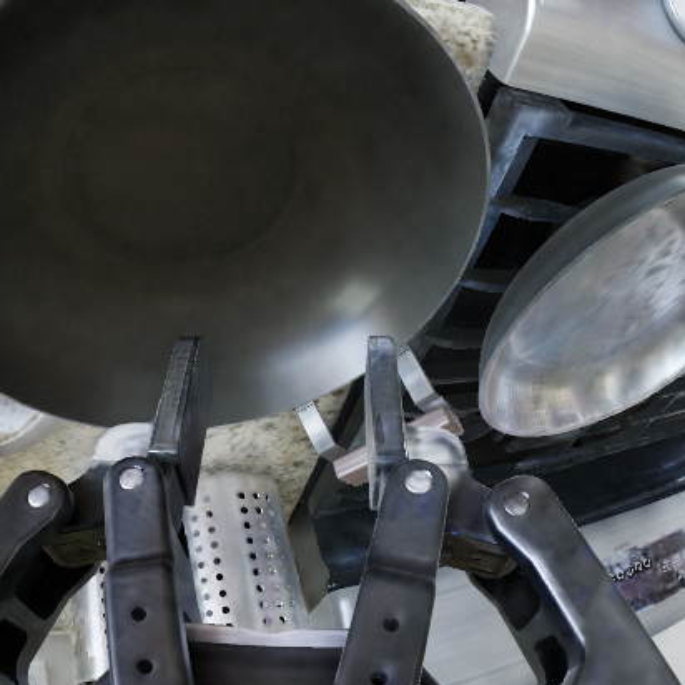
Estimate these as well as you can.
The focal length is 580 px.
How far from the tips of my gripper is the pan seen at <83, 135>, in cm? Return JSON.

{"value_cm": 16.9}

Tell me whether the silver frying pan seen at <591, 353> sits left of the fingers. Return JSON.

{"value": false}

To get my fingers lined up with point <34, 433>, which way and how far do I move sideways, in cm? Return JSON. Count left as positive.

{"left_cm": 21.8}

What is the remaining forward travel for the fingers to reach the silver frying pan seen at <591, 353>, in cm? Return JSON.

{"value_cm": 21.5}

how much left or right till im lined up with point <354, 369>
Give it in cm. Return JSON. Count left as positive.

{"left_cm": -2.9}

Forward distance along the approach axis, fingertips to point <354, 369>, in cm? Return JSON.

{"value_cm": 12.7}

